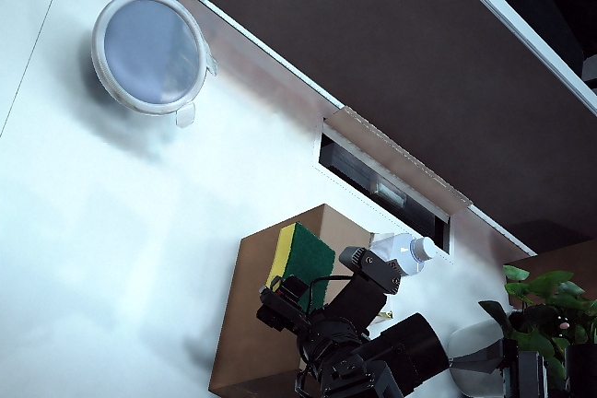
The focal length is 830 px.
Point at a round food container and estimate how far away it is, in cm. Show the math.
Pixel: (154, 80)
Endpoints: (94, 25), (204, 80)
Apparent span = sqrt((204 - 94)**2 + (80 - 25)**2) = 123 px
Physical span ~ 16.4 cm
Distance = focal length * physical span / apparent span = 830 * 16.4 / 123 = 110.7 cm
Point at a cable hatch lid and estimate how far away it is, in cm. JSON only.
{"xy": [359, 130], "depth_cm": 144.9}
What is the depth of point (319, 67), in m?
1.38
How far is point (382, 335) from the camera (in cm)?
81.1
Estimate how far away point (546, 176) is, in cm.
154.2
